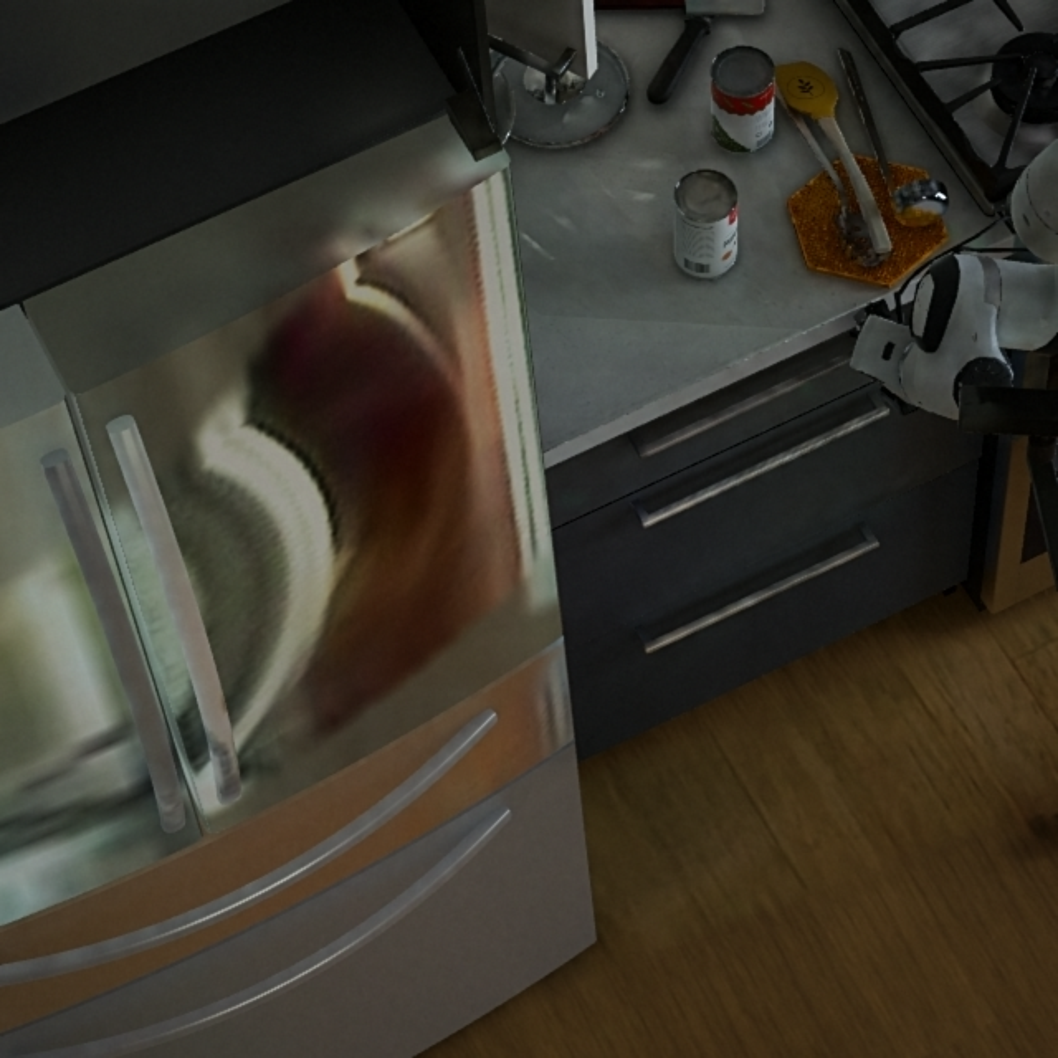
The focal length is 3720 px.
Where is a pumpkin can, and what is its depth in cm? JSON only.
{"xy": [705, 200], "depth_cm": 424.2}
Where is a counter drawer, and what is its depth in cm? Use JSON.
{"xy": [901, 551], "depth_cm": 488.7}
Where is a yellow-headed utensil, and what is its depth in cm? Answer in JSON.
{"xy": [817, 85], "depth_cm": 443.5}
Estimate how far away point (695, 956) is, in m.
4.862
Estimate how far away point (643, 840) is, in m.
4.951
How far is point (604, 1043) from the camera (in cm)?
480.6
